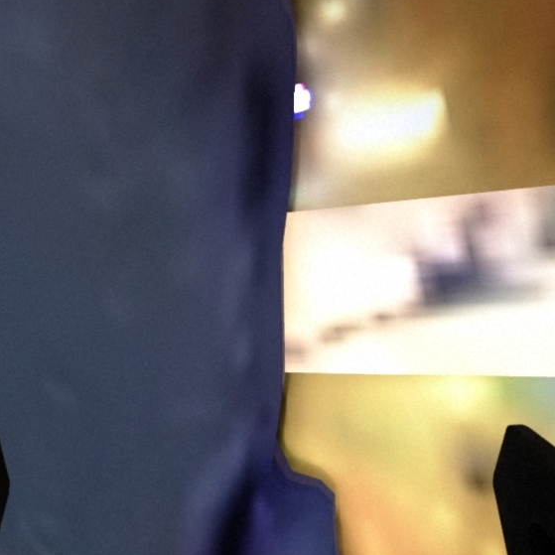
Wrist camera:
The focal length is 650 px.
Straight-line distance, the surface at (166, 6) to the surface at (179, 63): 1.1 centimeters.
Straight-line distance, the surface at (110, 293) to the surface at (52, 455): 5.2 centimeters.
Straight-line distance, the surface at (196, 500) to the surface at (280, 531): 2.5 centimeters.
Seen from the camera, the surface at (196, 500) lies at a depth of 17.0 centimeters.
The surface at (166, 6) lies at roughly 12.3 centimeters from the camera.
The depth of the surface at (179, 63) is 12.7 centimeters.
From the lens, the surface at (7, 96) is about 13.1 centimeters away.
